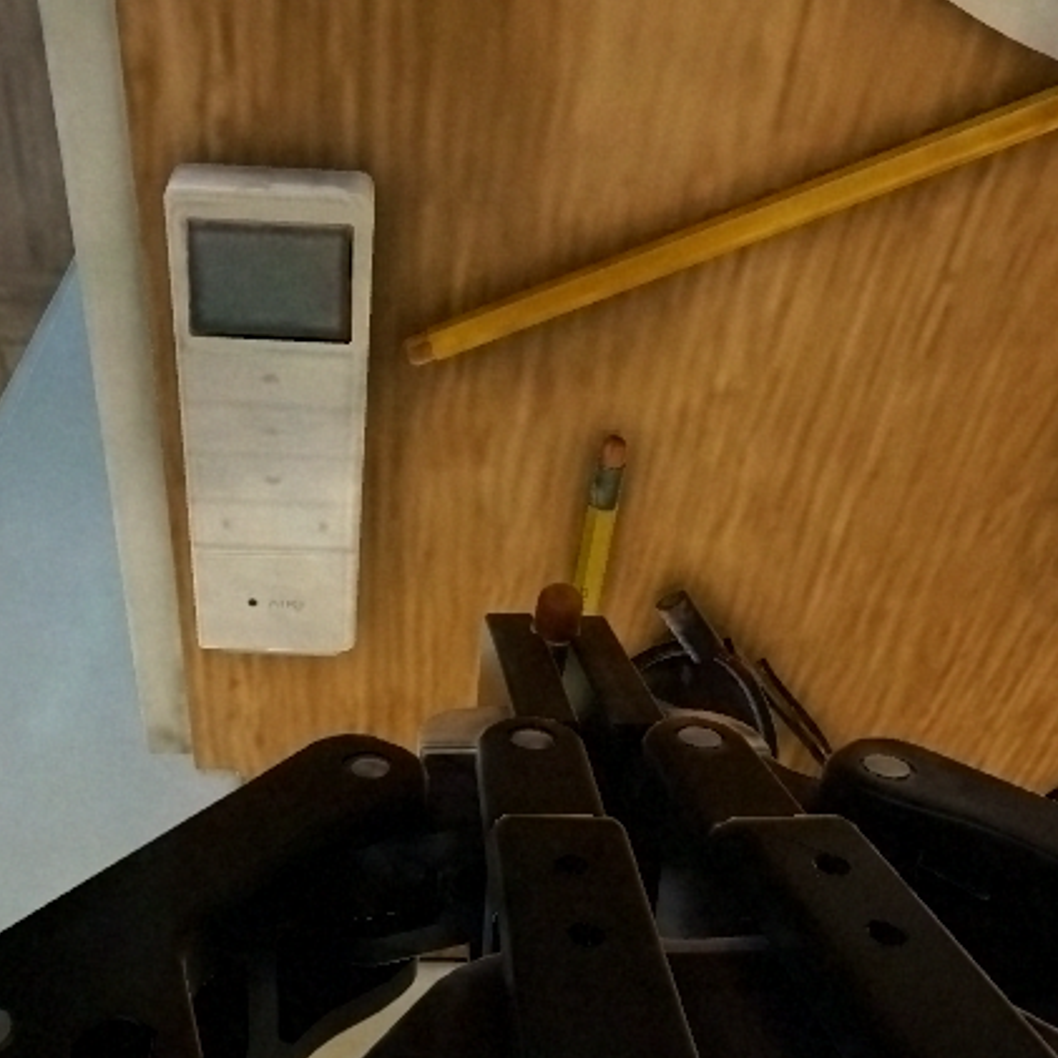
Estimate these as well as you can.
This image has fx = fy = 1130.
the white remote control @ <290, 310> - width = 42 mm
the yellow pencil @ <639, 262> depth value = 249 mm
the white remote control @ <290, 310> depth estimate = 246 mm
